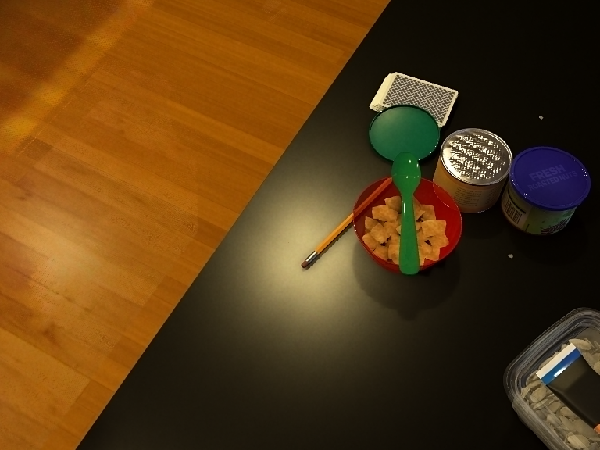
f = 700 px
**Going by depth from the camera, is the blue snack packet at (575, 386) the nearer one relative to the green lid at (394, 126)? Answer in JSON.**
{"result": true}

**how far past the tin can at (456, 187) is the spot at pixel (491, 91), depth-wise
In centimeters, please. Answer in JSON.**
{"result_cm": 14}

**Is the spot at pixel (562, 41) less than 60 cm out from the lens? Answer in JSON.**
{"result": false}

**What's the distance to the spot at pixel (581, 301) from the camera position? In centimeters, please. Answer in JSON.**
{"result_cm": 79}

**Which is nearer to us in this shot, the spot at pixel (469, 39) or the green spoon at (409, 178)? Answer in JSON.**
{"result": "green spoon at (409, 178)"}

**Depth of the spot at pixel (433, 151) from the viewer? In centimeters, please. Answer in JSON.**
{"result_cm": 90}

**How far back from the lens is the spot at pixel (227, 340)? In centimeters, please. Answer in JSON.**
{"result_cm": 76}

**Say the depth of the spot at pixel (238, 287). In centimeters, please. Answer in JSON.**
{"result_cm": 80}

